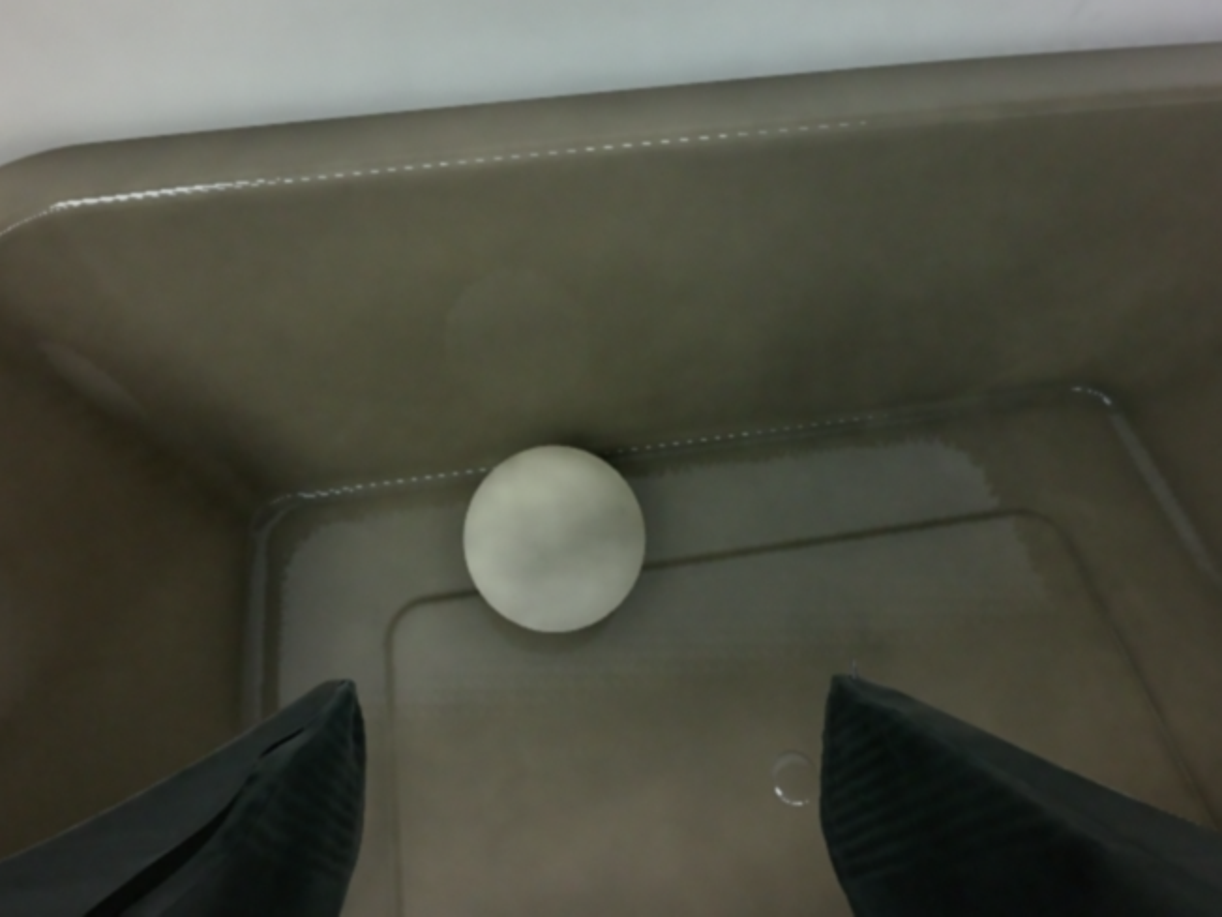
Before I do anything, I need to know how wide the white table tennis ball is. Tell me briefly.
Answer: Maybe 38 millimeters.
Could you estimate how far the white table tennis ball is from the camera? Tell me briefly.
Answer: Around 137 millimeters.
